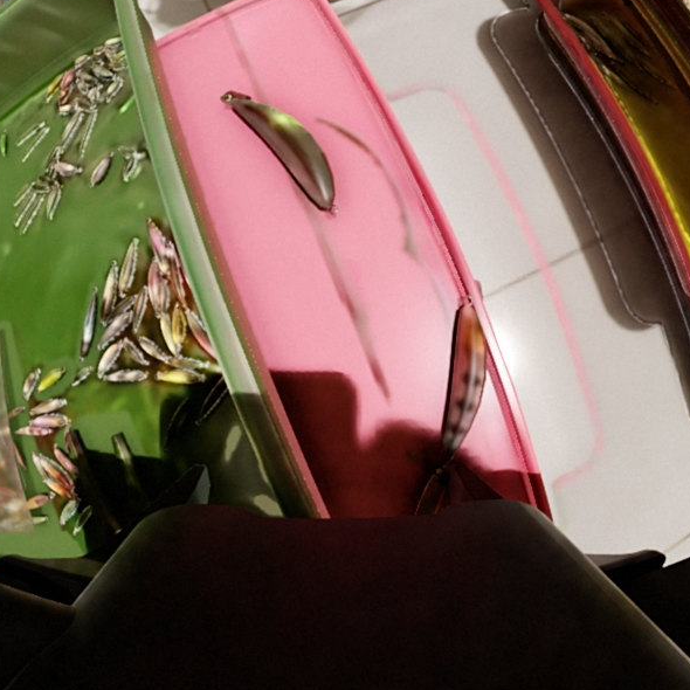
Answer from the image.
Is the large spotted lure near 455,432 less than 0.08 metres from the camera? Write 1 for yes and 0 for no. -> 0
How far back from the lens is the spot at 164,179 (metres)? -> 0.108 metres
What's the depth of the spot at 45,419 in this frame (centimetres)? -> 16.2 centimetres
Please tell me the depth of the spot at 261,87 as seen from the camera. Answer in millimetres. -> 161 millimetres
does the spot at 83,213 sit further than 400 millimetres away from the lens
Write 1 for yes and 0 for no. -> 0
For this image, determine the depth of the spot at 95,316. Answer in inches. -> 6.5 inches
